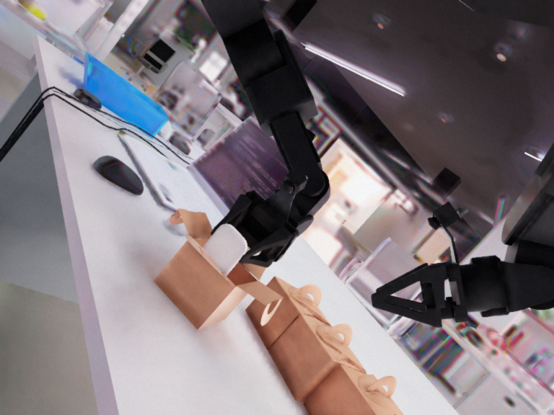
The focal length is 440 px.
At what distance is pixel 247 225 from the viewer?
704 mm

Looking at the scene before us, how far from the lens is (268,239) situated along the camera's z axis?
2.046ft

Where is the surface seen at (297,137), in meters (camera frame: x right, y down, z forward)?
(0.034, -0.116, 0.740)

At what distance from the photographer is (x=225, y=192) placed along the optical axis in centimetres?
119.5

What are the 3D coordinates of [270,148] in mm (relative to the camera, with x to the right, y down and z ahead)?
(-17, -162, 1219)

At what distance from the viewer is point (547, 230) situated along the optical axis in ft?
1.501

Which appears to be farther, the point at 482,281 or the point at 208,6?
the point at 208,6

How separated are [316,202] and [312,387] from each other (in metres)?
0.282

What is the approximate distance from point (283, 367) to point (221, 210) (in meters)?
0.567

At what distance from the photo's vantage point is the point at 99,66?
136.3 cm

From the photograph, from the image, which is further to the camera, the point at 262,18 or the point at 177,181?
the point at 177,181

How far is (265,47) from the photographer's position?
771 millimetres

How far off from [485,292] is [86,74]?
3.992ft

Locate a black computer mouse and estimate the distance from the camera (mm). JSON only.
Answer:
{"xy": [114, 169], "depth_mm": 827}

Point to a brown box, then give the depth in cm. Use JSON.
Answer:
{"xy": [300, 369], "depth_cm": 65.2}

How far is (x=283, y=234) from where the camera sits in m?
0.636

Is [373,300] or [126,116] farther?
[126,116]

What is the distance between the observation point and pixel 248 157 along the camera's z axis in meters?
1.238

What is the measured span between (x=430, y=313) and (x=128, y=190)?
0.598 metres
